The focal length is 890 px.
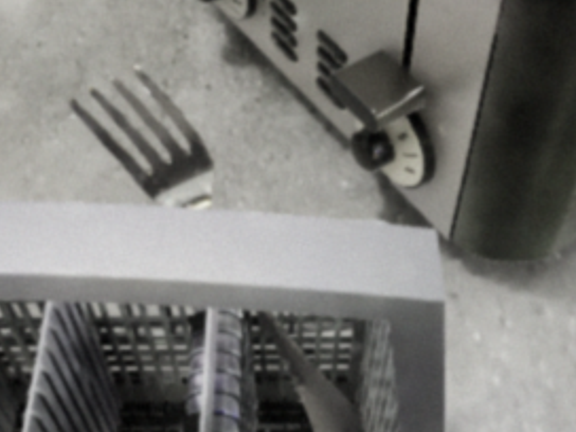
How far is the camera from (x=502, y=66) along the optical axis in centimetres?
31.0

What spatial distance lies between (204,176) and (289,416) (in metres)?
0.14

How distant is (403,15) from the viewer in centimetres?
34.5

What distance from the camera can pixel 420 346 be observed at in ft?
0.57

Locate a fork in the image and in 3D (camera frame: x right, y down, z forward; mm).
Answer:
(191,183), at (-29, -10, 269)

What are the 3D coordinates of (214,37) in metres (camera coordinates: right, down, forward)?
(-0.042, -0.102, 0.507)

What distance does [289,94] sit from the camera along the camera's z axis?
0.48m

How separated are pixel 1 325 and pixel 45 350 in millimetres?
67

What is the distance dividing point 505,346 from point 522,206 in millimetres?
67

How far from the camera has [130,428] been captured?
0.36 metres

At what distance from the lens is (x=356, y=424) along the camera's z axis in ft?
1.13

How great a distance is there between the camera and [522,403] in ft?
1.22

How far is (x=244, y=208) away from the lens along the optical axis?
43.4cm

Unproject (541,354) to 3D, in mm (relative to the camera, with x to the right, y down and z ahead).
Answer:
(110, 60, 384)
